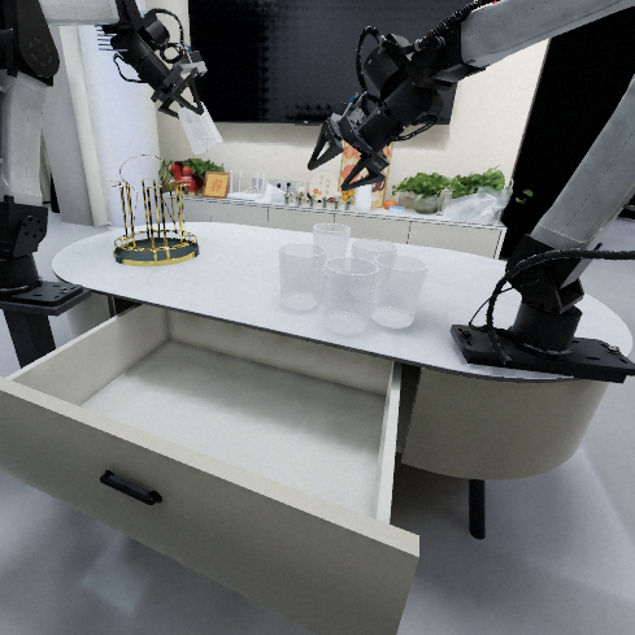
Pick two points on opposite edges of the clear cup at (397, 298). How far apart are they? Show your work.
Actual size ≈ 12.1 cm
Endpoints: (396, 328), (401, 254)
Size in pixels = √((401 - 396)² + (328 - 254)²) = 74 px
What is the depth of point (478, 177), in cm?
189.4
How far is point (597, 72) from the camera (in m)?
1.667
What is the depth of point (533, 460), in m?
0.491
